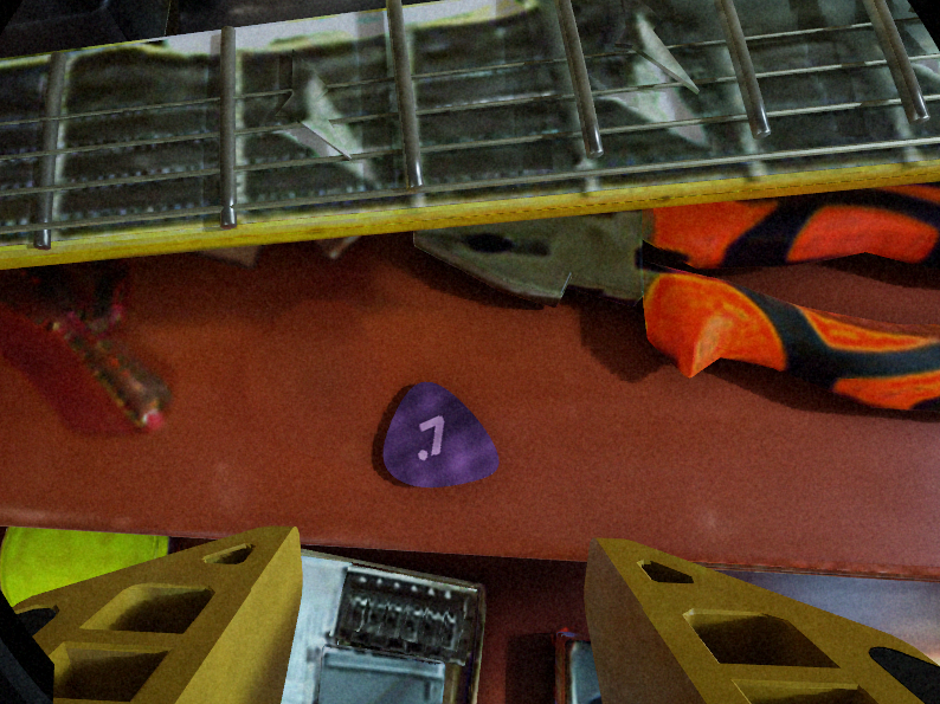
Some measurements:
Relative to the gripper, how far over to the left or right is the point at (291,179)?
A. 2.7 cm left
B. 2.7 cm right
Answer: A. 2.7 cm left
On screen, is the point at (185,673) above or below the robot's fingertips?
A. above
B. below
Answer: B. below
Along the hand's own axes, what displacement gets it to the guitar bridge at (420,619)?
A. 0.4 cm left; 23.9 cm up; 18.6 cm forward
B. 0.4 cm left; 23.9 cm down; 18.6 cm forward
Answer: B. 0.4 cm left; 23.9 cm down; 18.6 cm forward
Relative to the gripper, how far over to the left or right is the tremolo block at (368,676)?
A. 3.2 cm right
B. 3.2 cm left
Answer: B. 3.2 cm left
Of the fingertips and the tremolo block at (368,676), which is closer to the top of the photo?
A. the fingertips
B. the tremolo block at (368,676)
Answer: A. the fingertips
